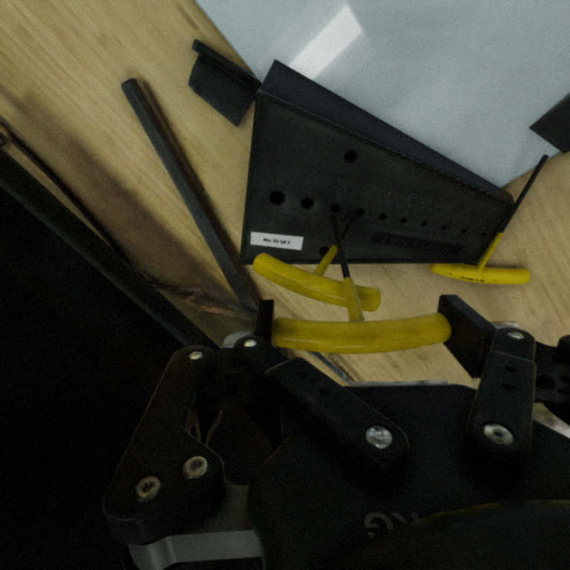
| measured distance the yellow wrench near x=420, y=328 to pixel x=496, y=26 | 0.20 m |
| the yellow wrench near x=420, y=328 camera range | 0.14 m |
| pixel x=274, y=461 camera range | 0.07 m |
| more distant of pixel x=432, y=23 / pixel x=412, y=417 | pixel x=432, y=23 |
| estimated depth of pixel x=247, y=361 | 0.11 m |
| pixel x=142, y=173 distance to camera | 0.30 m |
